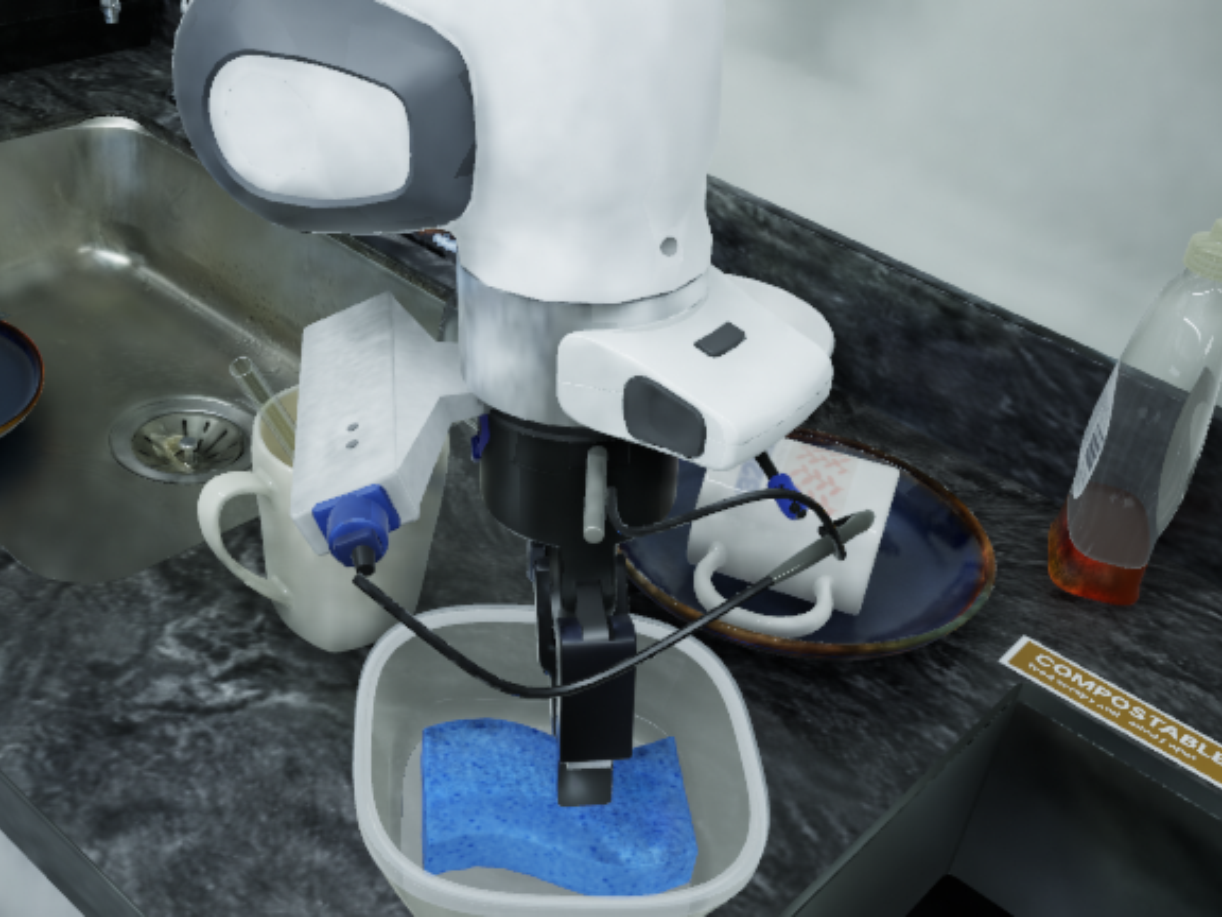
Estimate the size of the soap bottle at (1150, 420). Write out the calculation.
Actual span ≈ 19.4 cm
Edges: (1084, 598), (1204, 278)
Span in the image = √((1204 − 1084)² + (598 − 278)²) = 342 px
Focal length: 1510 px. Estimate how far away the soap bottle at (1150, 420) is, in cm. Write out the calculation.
Distance = focal length × actual span ÷ span in the image = 1510 × 19.4 ÷ 342 = 85.7 cm
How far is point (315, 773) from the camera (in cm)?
68.4
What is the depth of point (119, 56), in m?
1.368
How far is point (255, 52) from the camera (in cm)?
46.0
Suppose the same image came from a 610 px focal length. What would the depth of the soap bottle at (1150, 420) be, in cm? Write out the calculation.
Distance = focal length × actual span ÷ span in the image = 610 × 19.4 ÷ 342 = 34.6 cm
